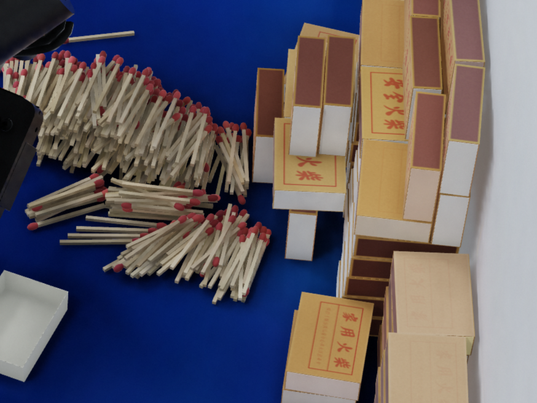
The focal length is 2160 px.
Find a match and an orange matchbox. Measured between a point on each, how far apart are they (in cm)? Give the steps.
Match: at (109, 35), depth ≈ 119.8 cm
Orange matchbox: at (340, 328), depth ≈ 104.1 cm
Gap across the image ≈ 20.0 cm
Depth gap = 119.8 - 104.1 = 15.7 cm
Straight-line distance = √(gap across the image² + depth gap²) = √(20.0² + 15.7²) = 25.4 cm
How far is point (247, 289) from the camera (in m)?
1.083
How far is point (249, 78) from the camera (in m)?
1.188
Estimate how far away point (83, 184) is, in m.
1.118
